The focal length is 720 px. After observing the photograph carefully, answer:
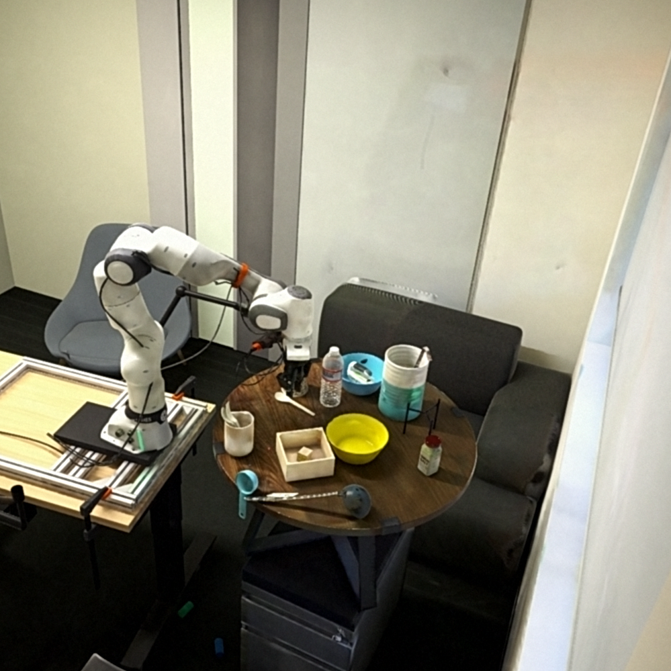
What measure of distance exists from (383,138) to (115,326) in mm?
1805

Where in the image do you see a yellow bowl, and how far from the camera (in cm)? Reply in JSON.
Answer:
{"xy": [350, 429], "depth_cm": 207.0}

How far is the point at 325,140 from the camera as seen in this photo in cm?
345.9

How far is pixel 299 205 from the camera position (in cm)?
367.7

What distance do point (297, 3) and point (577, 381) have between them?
2036 mm

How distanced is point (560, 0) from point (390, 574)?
2263mm

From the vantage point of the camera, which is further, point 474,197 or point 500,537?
point 474,197

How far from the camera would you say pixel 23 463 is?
2.197 m

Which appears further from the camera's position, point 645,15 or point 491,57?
point 491,57

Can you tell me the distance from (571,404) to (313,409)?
1.094m

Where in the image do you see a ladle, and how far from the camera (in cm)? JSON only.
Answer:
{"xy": [358, 504], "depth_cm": 177.6}

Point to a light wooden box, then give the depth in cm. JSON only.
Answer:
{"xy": [291, 449], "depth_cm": 201.0}

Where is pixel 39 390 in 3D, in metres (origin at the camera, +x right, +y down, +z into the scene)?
(-1.056, 0.197, 2.560)

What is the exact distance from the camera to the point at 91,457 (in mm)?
2259

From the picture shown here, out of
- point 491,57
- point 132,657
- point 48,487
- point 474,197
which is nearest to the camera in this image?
point 48,487

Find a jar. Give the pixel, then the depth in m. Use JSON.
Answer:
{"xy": [424, 465], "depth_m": 1.956}

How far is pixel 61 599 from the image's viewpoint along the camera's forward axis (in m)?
2.730

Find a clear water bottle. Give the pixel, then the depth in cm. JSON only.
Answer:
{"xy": [326, 390], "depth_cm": 216.0}

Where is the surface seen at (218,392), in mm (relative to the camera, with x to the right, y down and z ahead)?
(-641, 313, 3932)

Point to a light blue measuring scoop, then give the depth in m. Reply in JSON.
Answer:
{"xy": [242, 481], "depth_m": 1.876}

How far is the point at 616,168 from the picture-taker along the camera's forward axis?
301.8 centimetres

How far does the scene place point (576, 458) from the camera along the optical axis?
2.382 m

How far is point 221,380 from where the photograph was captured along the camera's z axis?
4.031 m
